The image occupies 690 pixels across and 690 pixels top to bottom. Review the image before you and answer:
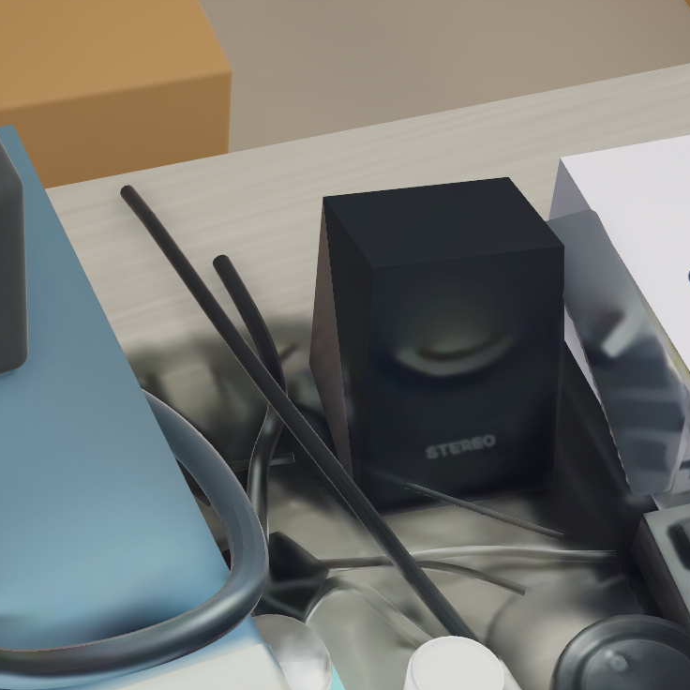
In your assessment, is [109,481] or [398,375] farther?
[398,375]

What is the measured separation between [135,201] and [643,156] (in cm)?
22.2

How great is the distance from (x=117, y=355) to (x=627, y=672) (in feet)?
0.76

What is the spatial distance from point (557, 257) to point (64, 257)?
23.5 centimetres

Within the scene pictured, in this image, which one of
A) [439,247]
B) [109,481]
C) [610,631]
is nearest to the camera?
[109,481]

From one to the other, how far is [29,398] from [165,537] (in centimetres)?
5.5

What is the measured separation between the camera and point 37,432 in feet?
1.42

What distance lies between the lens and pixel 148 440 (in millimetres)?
435

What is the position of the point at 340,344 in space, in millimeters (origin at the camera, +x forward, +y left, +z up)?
(659, 2, 0)

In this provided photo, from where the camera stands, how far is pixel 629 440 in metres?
0.66

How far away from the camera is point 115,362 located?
45.2 cm

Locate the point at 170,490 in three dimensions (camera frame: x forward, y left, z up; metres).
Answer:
(0.426, 0.043, -0.036)

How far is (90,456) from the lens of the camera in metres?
0.43

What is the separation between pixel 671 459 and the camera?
25.71 inches

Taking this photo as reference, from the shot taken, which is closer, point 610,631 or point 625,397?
point 610,631

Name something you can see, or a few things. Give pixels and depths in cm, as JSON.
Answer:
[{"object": "dark grey hose", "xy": [121, 663], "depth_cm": 38.0}, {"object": "translucent grey packaging", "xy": [594, 266], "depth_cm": 65.7}, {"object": "black speaker", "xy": [420, 296], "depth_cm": 64.0}]

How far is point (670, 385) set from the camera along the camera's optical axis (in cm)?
63.4

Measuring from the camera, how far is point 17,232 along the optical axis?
1.336ft
